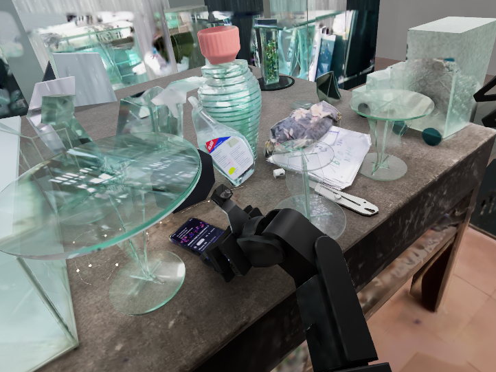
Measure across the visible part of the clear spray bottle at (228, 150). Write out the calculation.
Real span ≈ 21.5 cm
Edge pixels: (191, 111), (251, 175)
Span in the image = √((251 - 191)² + (175 - 111)²) = 88 px
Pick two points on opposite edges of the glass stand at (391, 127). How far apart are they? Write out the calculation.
Real span ≈ 21.3 cm
Edge pixels: (391, 88), (391, 180)
Span in the image = 180 - 88 = 92 px
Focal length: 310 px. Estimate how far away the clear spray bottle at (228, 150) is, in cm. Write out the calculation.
Distance = focal length × real span / span in the image = 310 × 21.5 / 88 = 75.7 cm
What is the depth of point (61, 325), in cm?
43.4
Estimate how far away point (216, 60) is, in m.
0.76
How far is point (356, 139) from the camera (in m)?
0.79
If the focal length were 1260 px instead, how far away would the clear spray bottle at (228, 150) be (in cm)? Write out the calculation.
Distance = focal length × real span / span in the image = 1260 × 21.5 / 88 = 307.8 cm
